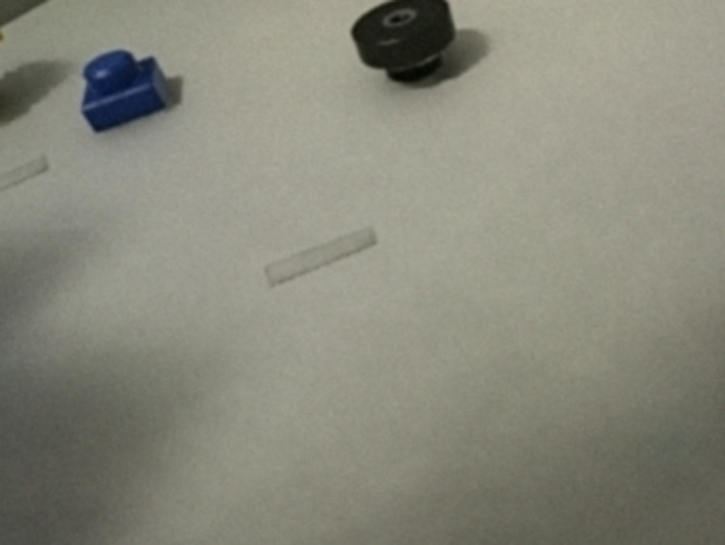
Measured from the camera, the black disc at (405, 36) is 0.251 m away.
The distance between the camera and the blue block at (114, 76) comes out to 0.307 m.
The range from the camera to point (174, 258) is 0.236 m.
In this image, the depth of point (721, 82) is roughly 0.213 m.
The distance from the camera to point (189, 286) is 0.223 m.
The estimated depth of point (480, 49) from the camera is 0.273 m.
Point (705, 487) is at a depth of 0.128 m.
